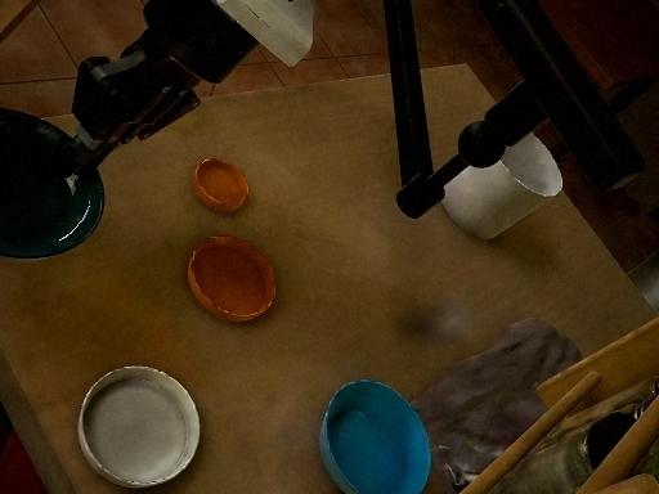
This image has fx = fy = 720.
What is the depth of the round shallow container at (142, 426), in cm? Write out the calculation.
Actual size: about 9.6 cm
Edge pixels: (139, 366), (139, 487)
Size in the image = 487 - 366 = 121 px
Depth = focal length * actual size / size in the image = 720 * 9.6 / 121 = 57.1 cm
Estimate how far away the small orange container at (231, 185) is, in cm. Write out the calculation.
Actual size: about 5.9 cm
Edge pixels: (199, 164), (240, 205)
Size in the image = sqrt((240 - 199)^2 + (205 - 164)^2) = 58 px
Depth = focal length * actual size / size in the image = 720 * 5.9 / 58 = 73.2 cm
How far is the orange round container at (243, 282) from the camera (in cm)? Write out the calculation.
Actual size: about 8.8 cm
Edge pixels: (198, 245), (264, 311)
Size in the image = sqrt((264 - 198)^2 + (311 - 245)^2) = 93 px
Depth = focal length * actual size / size in the image = 720 * 8.8 / 93 = 68.1 cm
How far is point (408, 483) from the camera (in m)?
0.653
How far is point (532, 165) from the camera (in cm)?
97.7
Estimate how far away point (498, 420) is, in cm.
75.0
